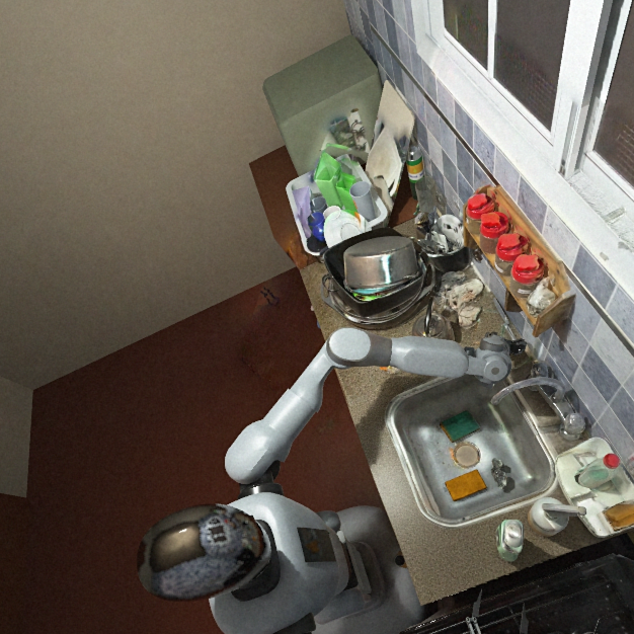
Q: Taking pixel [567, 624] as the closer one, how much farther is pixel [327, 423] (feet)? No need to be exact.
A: Around 5 feet
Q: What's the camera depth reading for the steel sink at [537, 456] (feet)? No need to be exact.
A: Around 4 feet
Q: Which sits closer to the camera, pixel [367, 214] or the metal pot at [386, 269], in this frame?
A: The metal pot at [386, 269]
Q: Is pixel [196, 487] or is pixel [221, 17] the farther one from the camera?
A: Pixel [196, 487]
